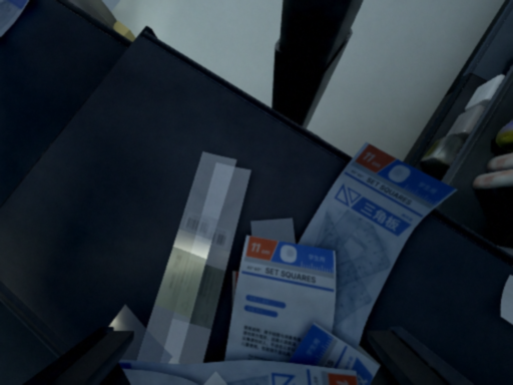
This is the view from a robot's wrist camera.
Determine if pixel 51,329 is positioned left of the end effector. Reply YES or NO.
YES.
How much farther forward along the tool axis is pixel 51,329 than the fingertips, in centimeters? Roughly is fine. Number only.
9
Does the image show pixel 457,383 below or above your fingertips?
Below.
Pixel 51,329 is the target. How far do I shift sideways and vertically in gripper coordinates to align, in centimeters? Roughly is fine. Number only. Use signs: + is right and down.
[-19, 7]
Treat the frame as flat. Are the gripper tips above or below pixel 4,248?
Below.
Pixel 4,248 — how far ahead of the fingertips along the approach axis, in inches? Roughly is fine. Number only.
4
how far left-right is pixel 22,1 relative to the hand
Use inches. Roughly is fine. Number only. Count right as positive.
-12
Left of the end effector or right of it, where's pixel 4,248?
left
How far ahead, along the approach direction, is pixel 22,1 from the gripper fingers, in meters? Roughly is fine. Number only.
0.12
